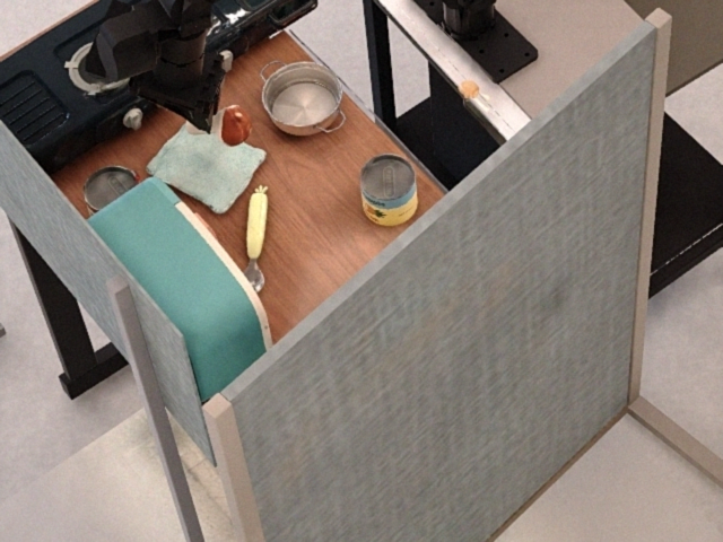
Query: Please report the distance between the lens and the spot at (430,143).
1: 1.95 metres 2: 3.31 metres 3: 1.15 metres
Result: 2
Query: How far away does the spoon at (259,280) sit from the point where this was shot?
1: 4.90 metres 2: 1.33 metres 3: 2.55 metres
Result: 3
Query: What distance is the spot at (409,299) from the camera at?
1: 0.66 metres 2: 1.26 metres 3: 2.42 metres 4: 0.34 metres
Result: 3
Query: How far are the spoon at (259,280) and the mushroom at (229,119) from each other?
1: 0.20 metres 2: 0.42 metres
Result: 1
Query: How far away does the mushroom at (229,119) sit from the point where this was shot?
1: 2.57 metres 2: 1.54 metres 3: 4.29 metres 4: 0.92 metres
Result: 1
